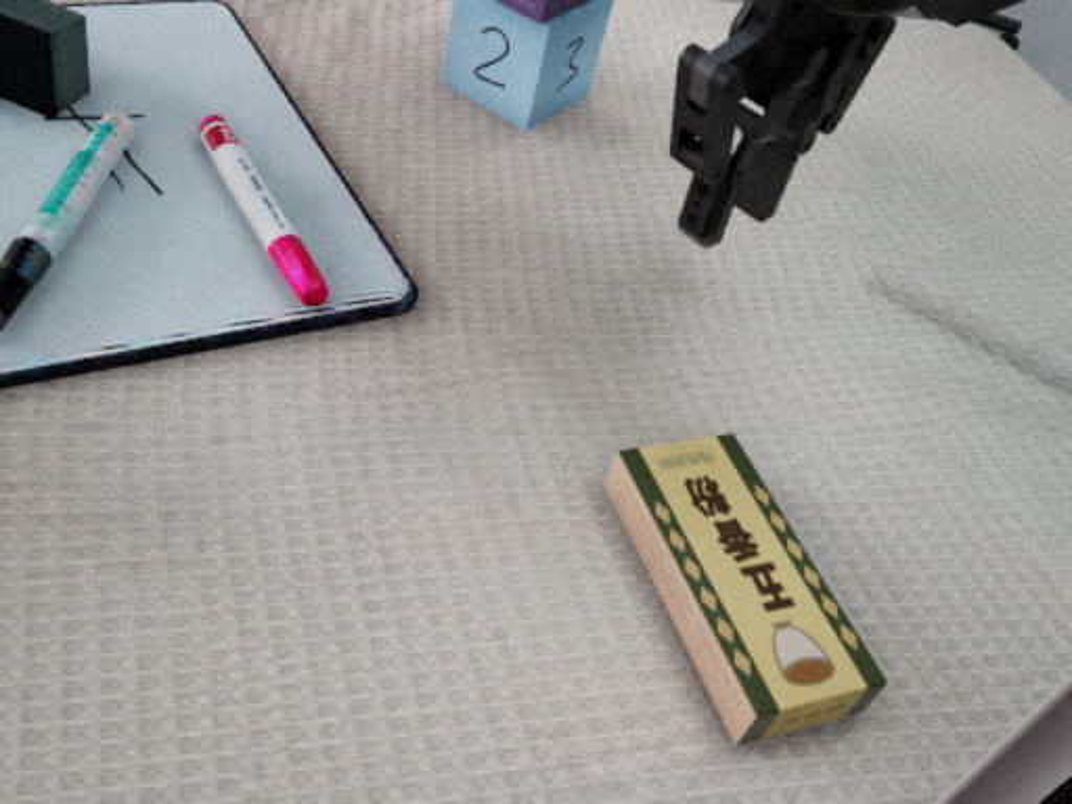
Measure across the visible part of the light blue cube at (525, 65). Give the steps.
True size ≈ 9.7 cm
Endpoints: (443, 65), (596, 65)
Apparent size = 596 − 443 = 153 px
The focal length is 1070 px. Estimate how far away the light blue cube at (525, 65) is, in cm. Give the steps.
Depth = focal length × true size ÷ apparent size = 1070 × 9.7 ÷ 153 = 67.8 cm
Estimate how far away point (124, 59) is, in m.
0.606
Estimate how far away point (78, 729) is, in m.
0.343
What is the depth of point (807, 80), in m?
0.448
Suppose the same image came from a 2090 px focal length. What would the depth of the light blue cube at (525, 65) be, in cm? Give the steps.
Depth = focal length × true size ÷ apparent size = 2090 × 9.7 ÷ 153 = 132.5 cm
